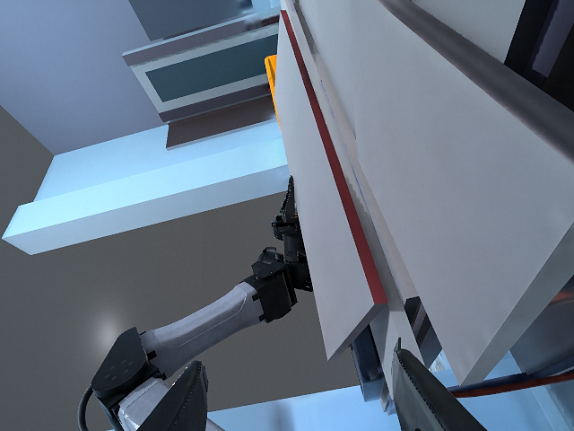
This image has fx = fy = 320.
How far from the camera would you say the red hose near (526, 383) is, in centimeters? 40.2cm
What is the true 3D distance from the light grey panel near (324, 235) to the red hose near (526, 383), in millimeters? 317mm
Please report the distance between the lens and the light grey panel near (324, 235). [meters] 0.402m
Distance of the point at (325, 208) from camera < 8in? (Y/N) N
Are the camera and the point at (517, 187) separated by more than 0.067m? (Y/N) Y
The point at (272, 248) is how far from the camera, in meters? 0.658m
